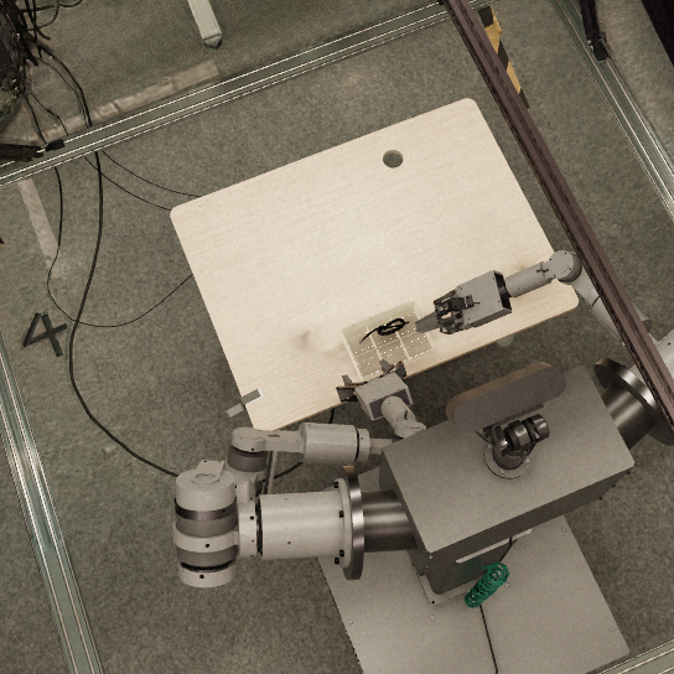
(1) In this picture, how far from the camera is the spot at (x=219, y=350)?
A. 1.5 metres B. 3.1 metres C. 0.7 metres
Solution: B.
(2) checking depth order, the spot at (x=238, y=211) or the spot at (x=451, y=88) nearer the camera?
A. the spot at (x=451, y=88) B. the spot at (x=238, y=211)
Solution: B.
(3) For the spot at (x=520, y=63) and the spot at (x=319, y=208), which is farther from the camera?
A. the spot at (x=319, y=208) B. the spot at (x=520, y=63)
Solution: B.
(4) How far away from the viewer does the spot at (x=155, y=647) sit?
A. 2.9 metres B. 4.2 metres
Solution: A.
(5) In this image, is the spot at (x=177, y=331) over 2 metres away from the camera?
A. Yes B. No
Solution: A.
(6) The spot at (x=520, y=63) is how far from the spot at (x=177, y=331)?
A. 1.4 metres B. 0.9 metres
Solution: A.
(7) Taking depth into account, what's the distance between the spot at (x=219, y=350) and the spot at (x=319, y=208)?
A. 0.4 metres B. 1.2 metres C. 0.3 metres D. 0.7 metres
Solution: D.
